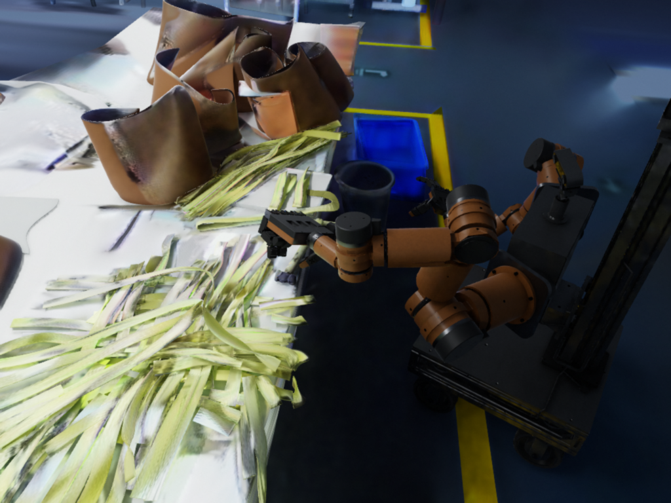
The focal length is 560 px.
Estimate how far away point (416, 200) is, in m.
3.289
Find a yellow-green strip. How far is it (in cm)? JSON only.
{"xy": [208, 194], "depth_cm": 175.1}
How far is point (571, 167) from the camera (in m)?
1.527
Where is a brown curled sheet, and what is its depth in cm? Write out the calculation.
Location: (163, 138)
Edge pixels: (102, 164), (203, 135)
Size in the image = sqrt((203 - 102)^2 + (164 - 135)^2) = 105 px
True size: about 31.6 cm
Distance from the camera = focal length * true size / size in the image = 560 * 31.6 / 105 = 168.5 cm
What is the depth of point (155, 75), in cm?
181.6
